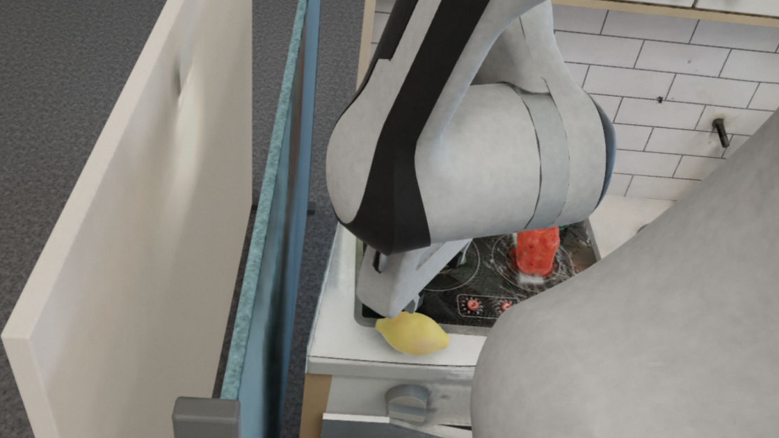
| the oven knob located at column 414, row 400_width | 41mm |
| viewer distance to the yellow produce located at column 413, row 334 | 687mm |
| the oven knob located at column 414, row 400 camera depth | 722mm |
